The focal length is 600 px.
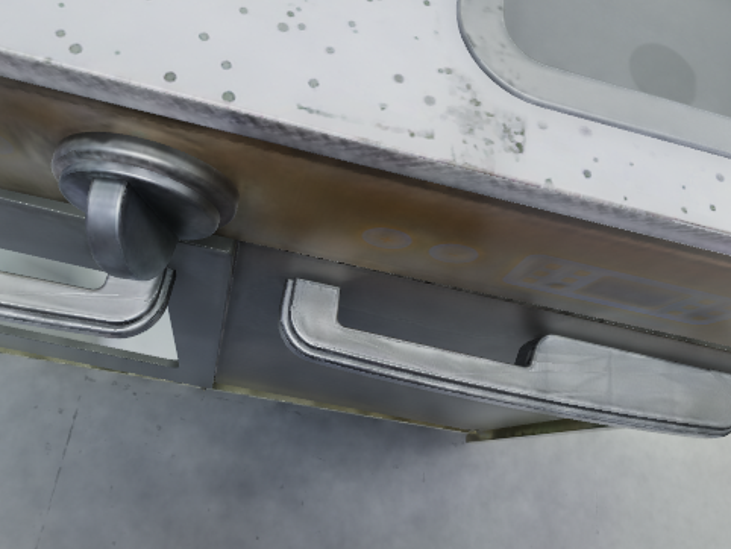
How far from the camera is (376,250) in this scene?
231 mm

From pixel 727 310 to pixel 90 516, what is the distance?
0.599 m

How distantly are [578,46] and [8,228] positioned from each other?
0.265m

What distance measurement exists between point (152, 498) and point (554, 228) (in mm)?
569

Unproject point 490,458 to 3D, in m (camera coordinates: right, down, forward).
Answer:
(0.149, 0.219, 0.729)

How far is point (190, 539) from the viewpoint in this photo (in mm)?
623

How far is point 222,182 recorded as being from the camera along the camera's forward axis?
18.1cm

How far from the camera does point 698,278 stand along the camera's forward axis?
216 millimetres

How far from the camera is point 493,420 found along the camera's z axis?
0.604 metres

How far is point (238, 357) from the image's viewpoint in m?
0.488

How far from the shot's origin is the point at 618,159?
0.175 meters

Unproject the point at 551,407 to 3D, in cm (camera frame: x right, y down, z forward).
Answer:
(8.9, 6.3, 29.3)

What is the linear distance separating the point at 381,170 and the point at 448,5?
5.4 centimetres

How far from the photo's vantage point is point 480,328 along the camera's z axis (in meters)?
0.315

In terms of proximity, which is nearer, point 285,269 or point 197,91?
point 197,91

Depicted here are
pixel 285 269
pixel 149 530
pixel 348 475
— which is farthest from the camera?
pixel 348 475

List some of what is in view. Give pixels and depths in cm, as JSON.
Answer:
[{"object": "oven knob", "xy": [131, 208], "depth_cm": 17.3}]

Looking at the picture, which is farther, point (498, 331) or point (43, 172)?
point (498, 331)
